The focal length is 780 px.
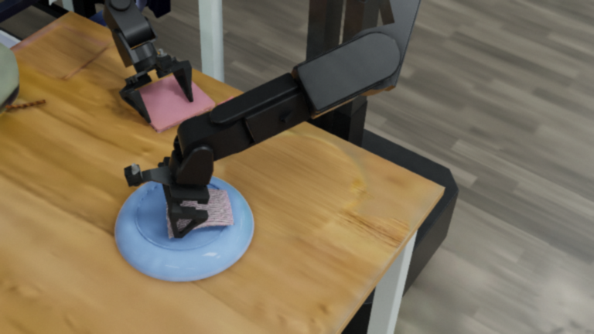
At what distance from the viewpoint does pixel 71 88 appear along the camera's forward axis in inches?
66.79

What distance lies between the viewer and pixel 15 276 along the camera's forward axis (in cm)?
133.7

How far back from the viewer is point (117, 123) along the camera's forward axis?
63.93 inches

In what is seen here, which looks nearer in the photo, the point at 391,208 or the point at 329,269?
the point at 329,269

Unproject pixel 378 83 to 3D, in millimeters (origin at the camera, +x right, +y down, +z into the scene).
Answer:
(130, -133, 1243)

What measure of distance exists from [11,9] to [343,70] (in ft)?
3.333

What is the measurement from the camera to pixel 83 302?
4.283 ft

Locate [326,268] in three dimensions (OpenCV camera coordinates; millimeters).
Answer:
(53, 180, 1379)

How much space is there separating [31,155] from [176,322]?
0.506 meters

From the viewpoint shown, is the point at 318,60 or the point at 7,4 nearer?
the point at 318,60

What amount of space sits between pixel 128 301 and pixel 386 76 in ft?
1.867

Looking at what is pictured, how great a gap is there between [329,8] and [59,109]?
0.632 metres

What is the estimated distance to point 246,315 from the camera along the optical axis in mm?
1302

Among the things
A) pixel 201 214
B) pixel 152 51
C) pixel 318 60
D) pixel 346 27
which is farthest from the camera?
pixel 346 27

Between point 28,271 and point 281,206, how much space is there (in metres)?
0.468

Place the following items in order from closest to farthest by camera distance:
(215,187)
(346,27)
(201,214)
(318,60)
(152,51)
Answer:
(318,60) → (201,214) → (215,187) → (152,51) → (346,27)

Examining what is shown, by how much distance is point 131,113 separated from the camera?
5.407 feet

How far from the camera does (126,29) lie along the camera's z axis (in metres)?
1.564

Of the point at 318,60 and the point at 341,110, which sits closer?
the point at 318,60

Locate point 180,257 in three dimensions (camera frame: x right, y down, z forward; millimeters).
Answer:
(-200, 155, 1339)

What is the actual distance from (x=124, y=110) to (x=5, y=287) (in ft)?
1.581

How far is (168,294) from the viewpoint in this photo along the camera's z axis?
1325mm

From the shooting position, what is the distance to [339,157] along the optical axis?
1581mm
